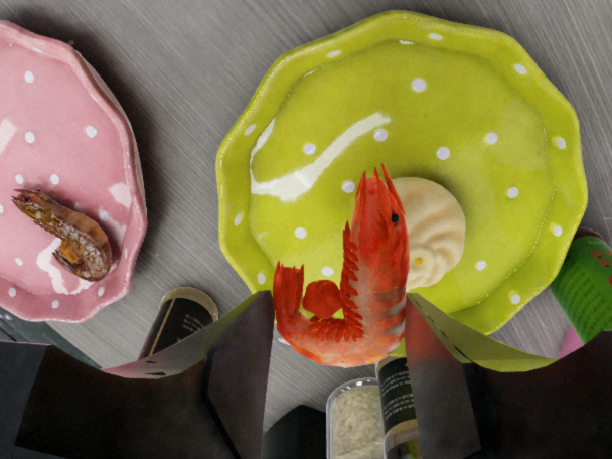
the brown shrimp at pixel x=82, y=232 horizontal side vs hand: Left
the brown shrimp at pixel x=82, y=232 distance from lens: 19.5 centimetres
